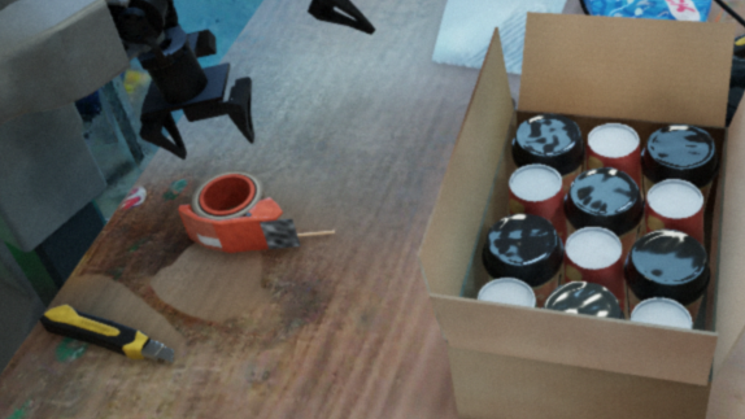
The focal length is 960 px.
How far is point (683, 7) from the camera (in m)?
1.426
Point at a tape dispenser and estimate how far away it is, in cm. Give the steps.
Position in the image: (212, 230)
Endpoints: (180, 216), (278, 207)
Apparent span = √((278 - 180)² + (216 - 207)²) = 98 px
Actual span ≈ 12.8 cm
Distance from the camera = focal length × actual span / apparent span = 960 × 12.8 / 98 = 125.4 cm
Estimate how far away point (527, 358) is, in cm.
89.8
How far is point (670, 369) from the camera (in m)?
0.835
